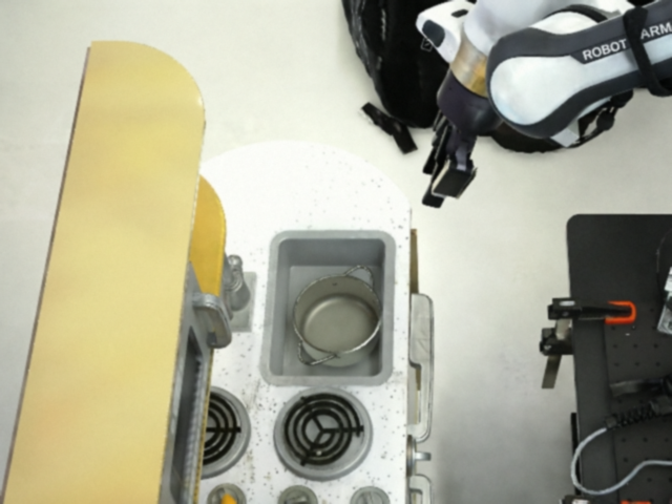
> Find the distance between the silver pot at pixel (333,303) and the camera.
Somewhere near 6.1 feet.
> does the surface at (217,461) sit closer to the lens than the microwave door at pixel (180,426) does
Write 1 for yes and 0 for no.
0
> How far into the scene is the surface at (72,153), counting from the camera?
I'd say 4.7 feet.
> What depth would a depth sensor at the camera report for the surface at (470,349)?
Roughly 7.8 feet.
